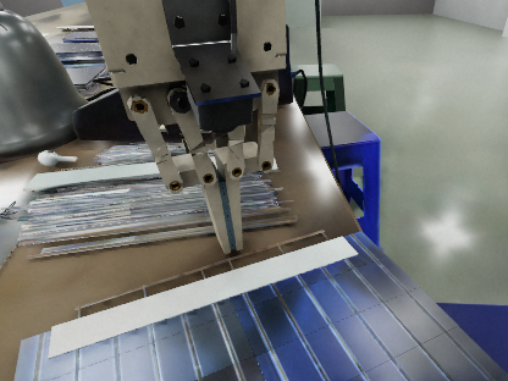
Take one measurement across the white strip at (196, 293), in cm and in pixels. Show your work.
Physical size ≈ 18.4 cm
Opposite edges: (50, 343), (349, 243)
Size in the image = √((349 - 50)² + (343 - 243)²) = 315 px
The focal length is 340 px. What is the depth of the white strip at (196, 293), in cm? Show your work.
Depth = focal length · physical size / size in the image = 340 · 18.4 / 315 = 19.9 cm
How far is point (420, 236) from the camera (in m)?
1.458
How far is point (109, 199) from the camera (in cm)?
28.3
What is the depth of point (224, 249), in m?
0.233
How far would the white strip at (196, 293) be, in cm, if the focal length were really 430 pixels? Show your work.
Depth = focal length · physical size / size in the image = 430 · 18.4 / 315 = 25.1 cm
